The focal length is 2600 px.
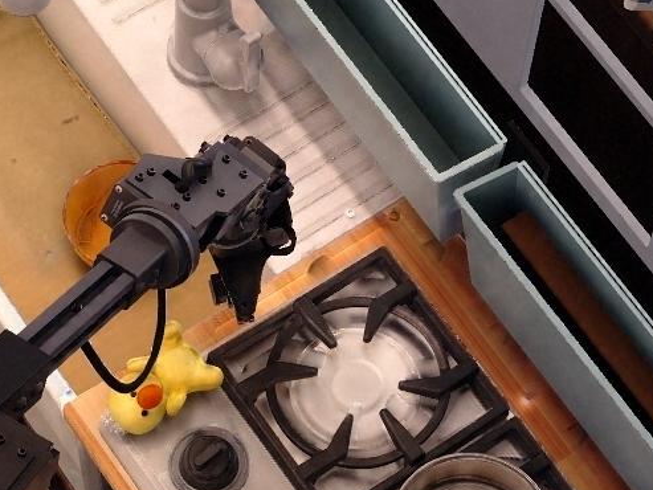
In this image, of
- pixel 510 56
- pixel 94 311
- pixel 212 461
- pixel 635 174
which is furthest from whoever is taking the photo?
pixel 635 174

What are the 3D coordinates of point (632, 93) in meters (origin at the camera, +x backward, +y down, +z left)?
(-1.319, -0.077, -0.156)

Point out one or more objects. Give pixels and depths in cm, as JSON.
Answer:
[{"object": "stove knob", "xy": [213, 470], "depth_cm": 156.8}, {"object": "tap lever", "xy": [235, 57], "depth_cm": 165.2}]

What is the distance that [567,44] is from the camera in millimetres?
1734

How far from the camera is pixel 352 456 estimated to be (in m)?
1.590

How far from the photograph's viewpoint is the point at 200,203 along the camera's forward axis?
1354 millimetres

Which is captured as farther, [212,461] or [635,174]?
[635,174]

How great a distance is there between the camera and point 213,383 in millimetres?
1579

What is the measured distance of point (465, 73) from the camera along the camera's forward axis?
1.927 m

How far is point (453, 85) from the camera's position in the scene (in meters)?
1.527

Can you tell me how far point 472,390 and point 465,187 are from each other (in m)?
0.165

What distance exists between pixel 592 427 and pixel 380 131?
219mm

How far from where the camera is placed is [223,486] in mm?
1574

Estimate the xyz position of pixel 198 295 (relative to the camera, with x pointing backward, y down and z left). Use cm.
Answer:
(-174.7, 3.4, 8.6)

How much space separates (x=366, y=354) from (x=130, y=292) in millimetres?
331

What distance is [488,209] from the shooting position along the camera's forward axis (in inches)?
60.32

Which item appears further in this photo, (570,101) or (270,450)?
(570,101)

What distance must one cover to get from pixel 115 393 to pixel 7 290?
19.8 cm
